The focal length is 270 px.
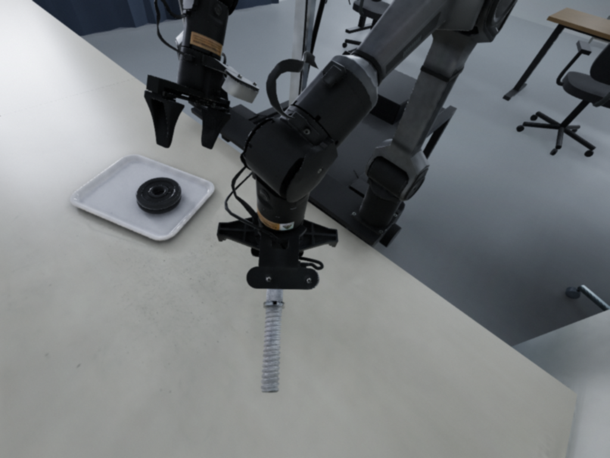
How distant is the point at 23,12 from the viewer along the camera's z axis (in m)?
1.188

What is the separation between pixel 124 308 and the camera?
48.2 cm

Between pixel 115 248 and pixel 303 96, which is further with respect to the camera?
pixel 115 248

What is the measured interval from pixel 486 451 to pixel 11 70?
1594 millimetres

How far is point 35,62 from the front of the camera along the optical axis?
950 mm

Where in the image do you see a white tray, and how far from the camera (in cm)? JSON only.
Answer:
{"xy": [112, 185], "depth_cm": 64.5}

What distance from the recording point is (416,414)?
43.3 cm

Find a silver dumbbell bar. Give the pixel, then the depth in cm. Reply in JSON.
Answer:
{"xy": [276, 309], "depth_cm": 39.6}

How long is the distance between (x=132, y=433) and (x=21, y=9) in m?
1.812

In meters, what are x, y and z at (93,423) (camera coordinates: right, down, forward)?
(-0.298, 0.273, 0.382)

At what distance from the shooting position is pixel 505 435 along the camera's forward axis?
429 mm

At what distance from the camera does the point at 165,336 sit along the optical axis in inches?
18.16

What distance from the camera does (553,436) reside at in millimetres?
435

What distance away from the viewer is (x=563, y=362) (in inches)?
21.98

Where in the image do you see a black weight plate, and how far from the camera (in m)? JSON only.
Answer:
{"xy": [161, 184], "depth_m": 0.628}

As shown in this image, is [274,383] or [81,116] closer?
[274,383]

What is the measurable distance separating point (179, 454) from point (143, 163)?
0.628 metres

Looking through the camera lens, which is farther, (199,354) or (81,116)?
(81,116)

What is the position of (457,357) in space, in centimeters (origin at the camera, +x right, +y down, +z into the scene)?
(27.8, 23.3, 49.4)

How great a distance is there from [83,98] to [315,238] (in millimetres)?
949
